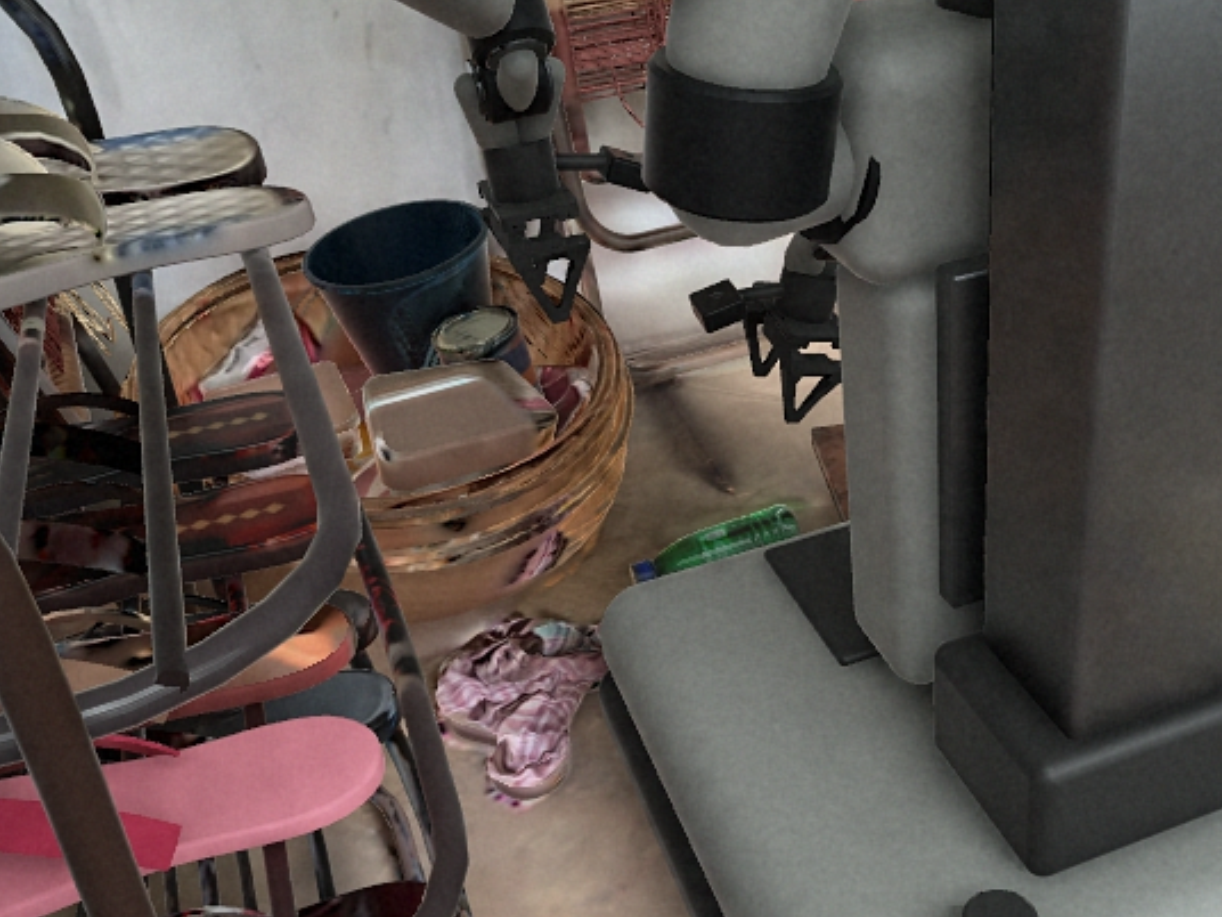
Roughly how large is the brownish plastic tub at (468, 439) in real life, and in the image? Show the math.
Actual size ≈ 17.5 cm
Opposite edges: (369, 438), (542, 395)
Apparent size = sqrt((542 - 369)^2 + (438 - 395)^2) = 178 px
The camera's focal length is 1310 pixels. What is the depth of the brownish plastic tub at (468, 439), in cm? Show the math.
Distance = focal length * actual size / apparent size = 1310 * 17.5 / 178 = 128.8 cm
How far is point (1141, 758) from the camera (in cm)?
71.6
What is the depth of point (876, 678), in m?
0.897
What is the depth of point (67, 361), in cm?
122.4
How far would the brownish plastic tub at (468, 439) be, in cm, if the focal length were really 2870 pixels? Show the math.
Distance = focal length * actual size / apparent size = 2870 * 17.5 / 178 = 282.2 cm
